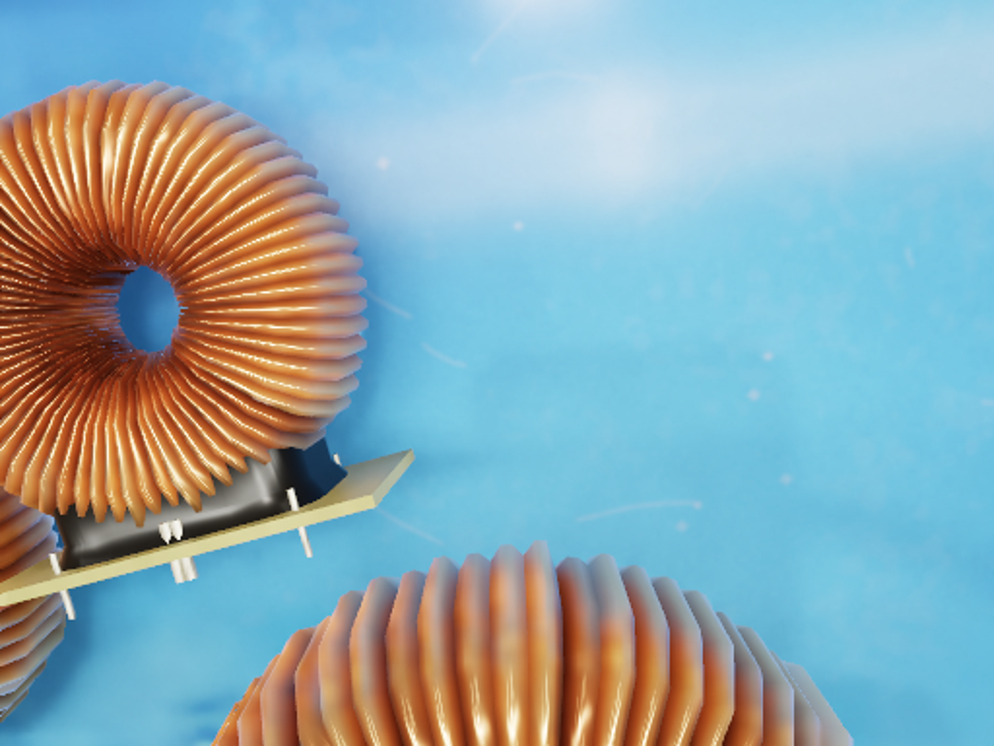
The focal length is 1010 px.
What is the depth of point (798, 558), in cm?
14.3
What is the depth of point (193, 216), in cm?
11.4
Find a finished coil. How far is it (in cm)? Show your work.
Location: (88, 408)
Opposite edges: (207, 99), (207, 551)
Span in pixels = 551 - 99 = 452 px
Actual span ~ 5.2 cm
Distance = focal length * actual span / span in pixels = 1010 * 5.2 / 452 = 11.6 cm
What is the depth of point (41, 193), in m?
0.114
